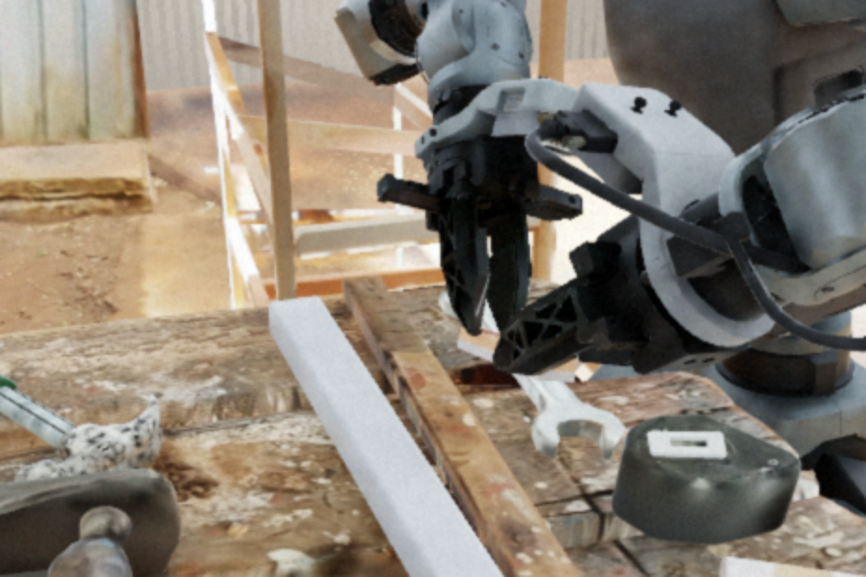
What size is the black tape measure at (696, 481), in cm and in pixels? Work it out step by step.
Real span ≈ 8.5 cm
Edge pixels: (619, 464), (791, 502)
Span in pixels = √((791 − 619)² + (502 − 464)²) = 176 px
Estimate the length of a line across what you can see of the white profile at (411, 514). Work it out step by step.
Real span ≈ 3.9 cm
Edge pixels: (384, 533), (447, 491)
Span in pixels = √((447 − 384)² + (533 − 491)²) = 76 px
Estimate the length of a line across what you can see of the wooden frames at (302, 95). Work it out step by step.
Real span ≈ 44.4 cm
Edge pixels: (212, 104), (404, 86)
Span in pixels = √((404 − 212)² + (104 − 86)²) = 193 px
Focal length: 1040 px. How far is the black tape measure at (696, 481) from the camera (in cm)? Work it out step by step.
Distance = focal length × real span / span in pixels = 1040 × 8.5 / 176 = 50.2 cm
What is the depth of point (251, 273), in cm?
207.6
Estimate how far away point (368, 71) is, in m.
0.749
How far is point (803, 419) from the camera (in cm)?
70.4
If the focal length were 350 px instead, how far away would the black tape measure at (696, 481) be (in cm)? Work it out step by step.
Distance = focal length × real span / span in pixels = 350 × 8.5 / 176 = 16.9 cm
